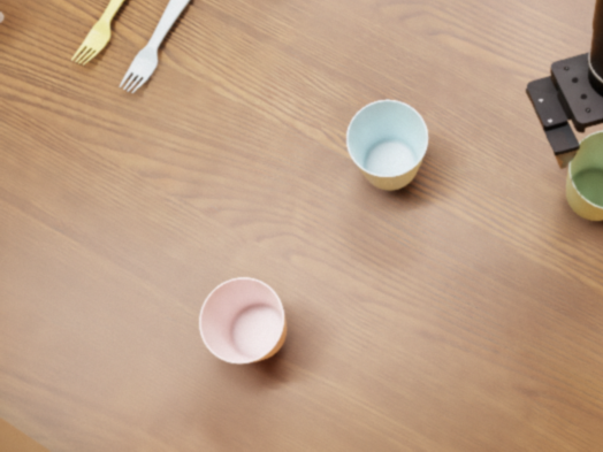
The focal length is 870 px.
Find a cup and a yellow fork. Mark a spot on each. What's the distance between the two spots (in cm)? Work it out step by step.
Cup: pixel (372, 140), depth ≈ 88.4 cm
Yellow fork: pixel (94, 39), depth ≈ 94.7 cm
Gap in the image plane ≈ 32.1 cm
Depth gap = 94.7 - 88.4 = 6.3 cm
Distance = √(gap in the image plane² + depth gap²) = √(32.1² + 6.3²) = 32.7 cm
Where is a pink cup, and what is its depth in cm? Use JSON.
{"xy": [257, 334], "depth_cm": 84.6}
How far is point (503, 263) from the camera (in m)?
0.854
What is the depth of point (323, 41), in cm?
93.4
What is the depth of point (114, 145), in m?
0.914
